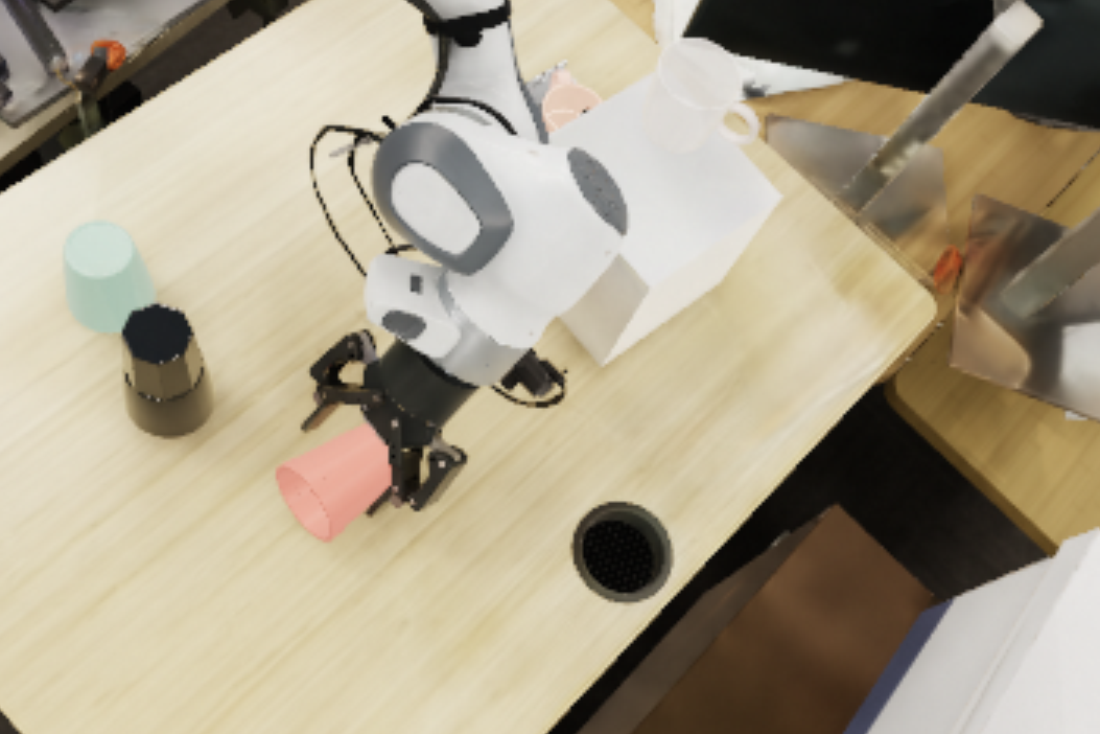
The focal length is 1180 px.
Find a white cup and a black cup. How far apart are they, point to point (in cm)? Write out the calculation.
White cup: pixel (709, 89), depth ≈ 102.7 cm
Black cup: pixel (161, 340), depth ≈ 90.9 cm
Offset in the image plane ≈ 49.3 cm
Depth offset = 102.7 - 90.9 = 11.8 cm
Straight-line distance = √(offset in the image plane² + depth offset²) = √(49.3² + 11.8²) = 50.7 cm
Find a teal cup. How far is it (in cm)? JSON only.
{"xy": [101, 287], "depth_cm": 97.7}
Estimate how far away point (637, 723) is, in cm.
140.2
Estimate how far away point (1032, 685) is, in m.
0.966
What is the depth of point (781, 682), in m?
1.435
